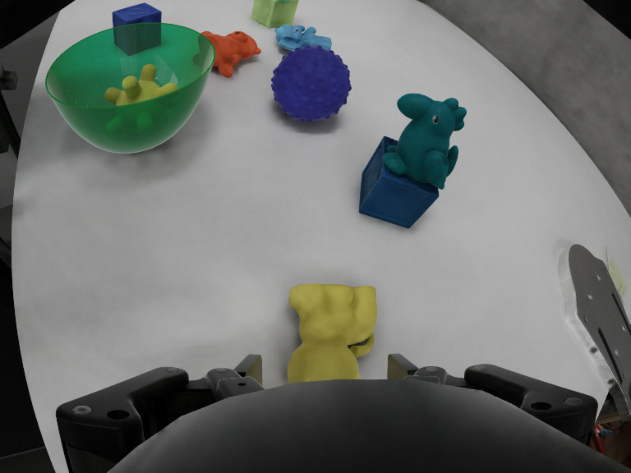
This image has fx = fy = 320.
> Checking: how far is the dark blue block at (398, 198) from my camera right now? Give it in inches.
10.5
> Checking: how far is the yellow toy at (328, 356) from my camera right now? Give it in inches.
6.9
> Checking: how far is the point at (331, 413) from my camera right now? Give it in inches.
0.9
